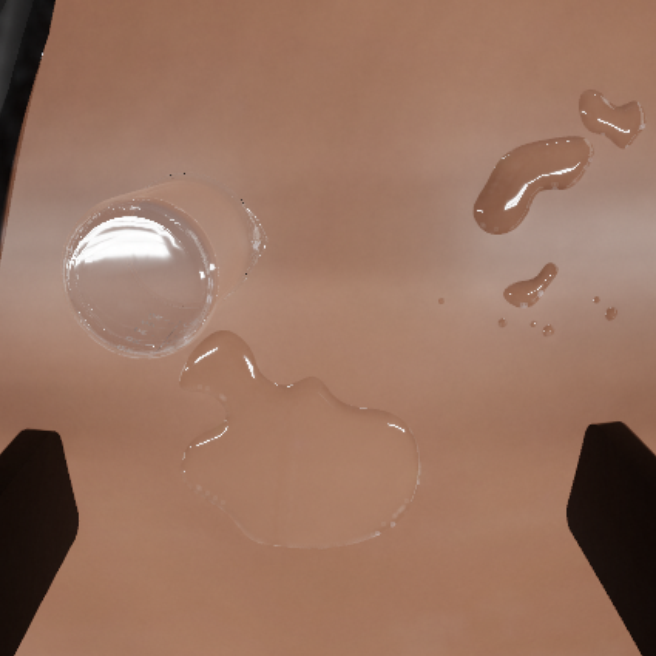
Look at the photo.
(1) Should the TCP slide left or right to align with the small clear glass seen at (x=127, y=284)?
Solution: Left.
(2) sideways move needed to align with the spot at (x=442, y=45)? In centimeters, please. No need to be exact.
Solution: Right 4 cm.
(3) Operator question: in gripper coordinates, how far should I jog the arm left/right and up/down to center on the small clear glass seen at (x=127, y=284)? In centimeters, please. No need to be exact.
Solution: Left 5 cm; up 2 cm.
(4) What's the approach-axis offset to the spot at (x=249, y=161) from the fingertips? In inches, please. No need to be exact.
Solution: Around 4 in.
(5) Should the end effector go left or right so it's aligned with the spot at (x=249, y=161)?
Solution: Left.
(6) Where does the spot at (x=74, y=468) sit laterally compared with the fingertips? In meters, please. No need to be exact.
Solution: Left 0.10 m.
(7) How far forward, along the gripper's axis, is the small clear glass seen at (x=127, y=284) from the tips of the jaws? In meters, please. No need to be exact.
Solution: Around 0.04 m.
